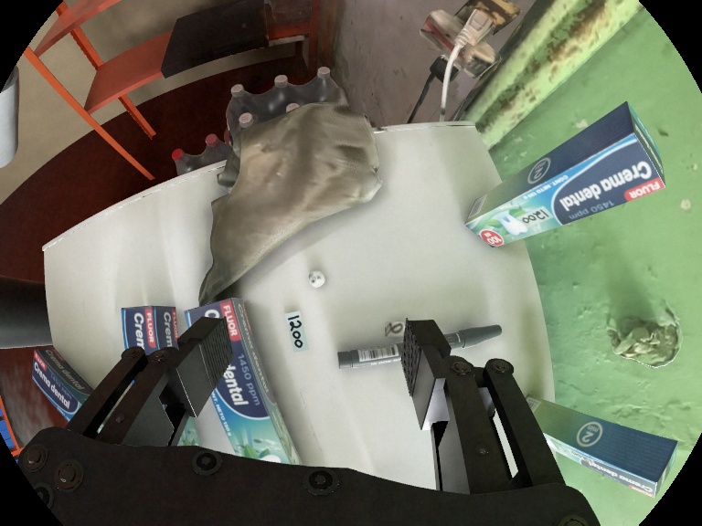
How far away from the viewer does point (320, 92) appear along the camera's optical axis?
54.2 cm

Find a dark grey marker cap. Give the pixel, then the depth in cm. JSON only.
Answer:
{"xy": [478, 336], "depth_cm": 20.9}

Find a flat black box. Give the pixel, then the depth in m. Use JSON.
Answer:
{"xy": [199, 30], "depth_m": 0.557}

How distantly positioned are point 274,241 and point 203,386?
0.461 feet

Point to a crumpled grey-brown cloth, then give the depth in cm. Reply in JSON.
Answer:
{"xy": [298, 189], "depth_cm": 17.8}

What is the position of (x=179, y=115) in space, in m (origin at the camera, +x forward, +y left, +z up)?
(1.158, 0.983, 0.847)

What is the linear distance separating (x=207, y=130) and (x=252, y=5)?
733 millimetres

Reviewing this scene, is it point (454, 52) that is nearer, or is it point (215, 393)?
point (215, 393)

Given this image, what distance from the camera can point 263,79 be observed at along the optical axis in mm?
1260

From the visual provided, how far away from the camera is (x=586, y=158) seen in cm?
9.8

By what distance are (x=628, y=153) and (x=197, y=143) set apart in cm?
153.4

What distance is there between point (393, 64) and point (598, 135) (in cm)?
58.8

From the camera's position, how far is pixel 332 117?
6.60 inches

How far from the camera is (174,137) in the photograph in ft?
3.723

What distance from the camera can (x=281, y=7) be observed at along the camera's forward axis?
1.978ft

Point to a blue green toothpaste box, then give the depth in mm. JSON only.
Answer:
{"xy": [79, 394], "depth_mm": 138}

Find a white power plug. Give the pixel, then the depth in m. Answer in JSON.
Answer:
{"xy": [475, 27], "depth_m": 0.160}

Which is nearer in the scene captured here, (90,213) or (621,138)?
(621,138)

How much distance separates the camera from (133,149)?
1090mm

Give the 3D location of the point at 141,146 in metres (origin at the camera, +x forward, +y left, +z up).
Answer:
(1.099, 1.194, 0.664)

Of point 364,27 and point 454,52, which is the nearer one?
point 454,52

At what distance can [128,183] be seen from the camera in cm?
106.1
